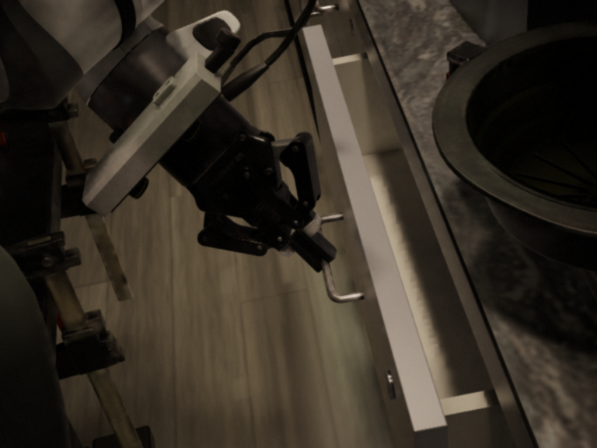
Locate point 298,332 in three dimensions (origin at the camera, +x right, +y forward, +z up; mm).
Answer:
(-1, 1573, -201)

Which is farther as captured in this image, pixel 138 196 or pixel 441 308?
pixel 441 308

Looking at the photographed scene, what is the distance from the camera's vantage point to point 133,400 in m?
1.511

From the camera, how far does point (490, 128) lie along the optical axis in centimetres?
49.0

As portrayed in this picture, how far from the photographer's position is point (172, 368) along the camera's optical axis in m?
1.553

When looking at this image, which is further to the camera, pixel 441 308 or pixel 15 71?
pixel 441 308

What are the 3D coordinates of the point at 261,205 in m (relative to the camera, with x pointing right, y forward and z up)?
(-0.031, 0.712, 0.015)

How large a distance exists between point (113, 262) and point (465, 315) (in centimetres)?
36.8

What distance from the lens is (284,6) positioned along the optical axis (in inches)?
100.18

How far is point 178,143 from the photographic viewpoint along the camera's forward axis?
2.143ft

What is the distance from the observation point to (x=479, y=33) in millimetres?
687

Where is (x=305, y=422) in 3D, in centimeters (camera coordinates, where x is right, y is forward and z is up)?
(1.1, 142.2, -33.2)

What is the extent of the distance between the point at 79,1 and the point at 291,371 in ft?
3.489

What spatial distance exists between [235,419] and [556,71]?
1066 millimetres

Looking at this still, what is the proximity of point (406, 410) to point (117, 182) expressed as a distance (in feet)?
0.856

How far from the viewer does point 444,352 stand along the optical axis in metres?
0.688

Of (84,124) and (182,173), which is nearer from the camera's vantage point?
(182,173)

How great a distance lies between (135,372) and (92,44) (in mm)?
1095

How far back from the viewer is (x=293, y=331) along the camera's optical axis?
1.576 m

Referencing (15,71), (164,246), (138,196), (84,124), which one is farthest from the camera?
(84,124)

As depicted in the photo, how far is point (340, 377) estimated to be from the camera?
148.2cm

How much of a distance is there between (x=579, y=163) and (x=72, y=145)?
18.36 inches

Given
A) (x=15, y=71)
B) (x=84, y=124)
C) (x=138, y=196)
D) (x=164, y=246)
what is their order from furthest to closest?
(x=84, y=124) > (x=164, y=246) > (x=138, y=196) > (x=15, y=71)
